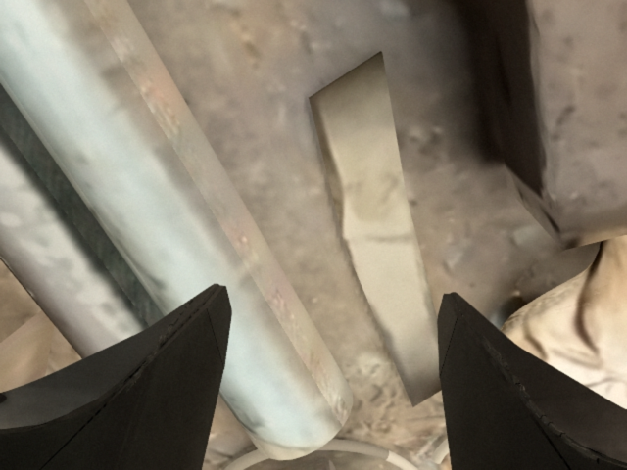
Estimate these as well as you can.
What's the extra depth of the point at (218,177) beyond the point at (72,399) (inches)?
5.6 inches

What's the camera's distance to the beige-grey strip @ (364,187) (inches)?
10.2 inches

How far away does the point at (268,416) sit from the point where this was shot (inches)?
9.8 inches

